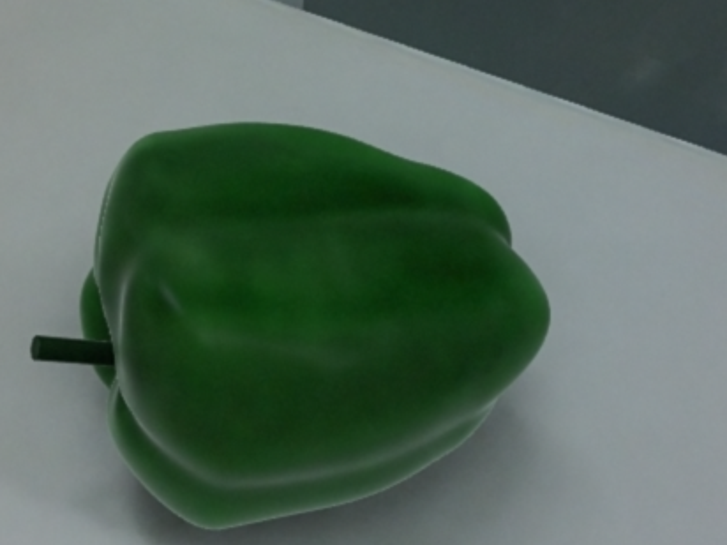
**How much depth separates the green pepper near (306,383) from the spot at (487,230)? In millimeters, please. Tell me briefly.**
Roughly 39mm farther from the camera.

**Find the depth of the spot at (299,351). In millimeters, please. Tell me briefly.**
Around 142mm.

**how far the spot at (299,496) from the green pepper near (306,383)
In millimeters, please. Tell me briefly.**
Approximately 31mm.

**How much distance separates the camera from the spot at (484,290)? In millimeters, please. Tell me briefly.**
Somewhere near 166mm.

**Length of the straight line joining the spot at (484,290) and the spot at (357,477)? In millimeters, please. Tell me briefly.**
~41mm

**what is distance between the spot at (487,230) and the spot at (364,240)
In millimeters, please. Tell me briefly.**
Best guess: 32mm.

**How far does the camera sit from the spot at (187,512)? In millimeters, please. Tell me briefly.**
Roughly 164mm from the viewpoint.

